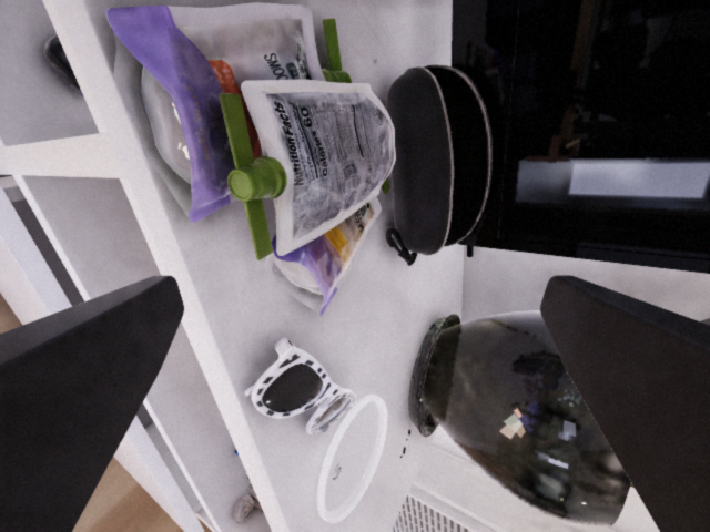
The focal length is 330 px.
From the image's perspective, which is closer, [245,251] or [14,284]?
[245,251]

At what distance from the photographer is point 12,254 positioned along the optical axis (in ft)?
0.87

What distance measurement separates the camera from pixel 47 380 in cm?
4.6

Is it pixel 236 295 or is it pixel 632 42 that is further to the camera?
pixel 632 42

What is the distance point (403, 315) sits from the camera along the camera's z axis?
0.38 m

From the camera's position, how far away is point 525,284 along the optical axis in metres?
0.59

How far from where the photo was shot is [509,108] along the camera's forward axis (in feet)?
0.91

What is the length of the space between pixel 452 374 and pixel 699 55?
0.36 metres

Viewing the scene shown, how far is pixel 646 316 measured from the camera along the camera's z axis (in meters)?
0.05

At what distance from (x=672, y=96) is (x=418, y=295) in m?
0.28

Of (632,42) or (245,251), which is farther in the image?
(632,42)

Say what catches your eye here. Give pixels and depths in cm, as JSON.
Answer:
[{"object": "plant saucer", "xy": [426, 417], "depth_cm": 51.5}, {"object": "food pouch", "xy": [305, 176], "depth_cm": 15.7}, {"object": "white sunglasses", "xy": [290, 387], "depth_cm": 19.5}, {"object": "white ring", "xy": [344, 489], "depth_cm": 32.4}]

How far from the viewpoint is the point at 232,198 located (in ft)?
0.52

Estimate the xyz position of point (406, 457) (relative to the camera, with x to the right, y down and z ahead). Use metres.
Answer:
(0.075, 0.279, 0.476)

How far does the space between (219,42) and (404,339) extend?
340 mm

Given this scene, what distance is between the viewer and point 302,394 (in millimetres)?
203

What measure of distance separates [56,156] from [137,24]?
12.4 centimetres

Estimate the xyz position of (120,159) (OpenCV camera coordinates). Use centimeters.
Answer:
(-10.2, -4.7, 14.2)
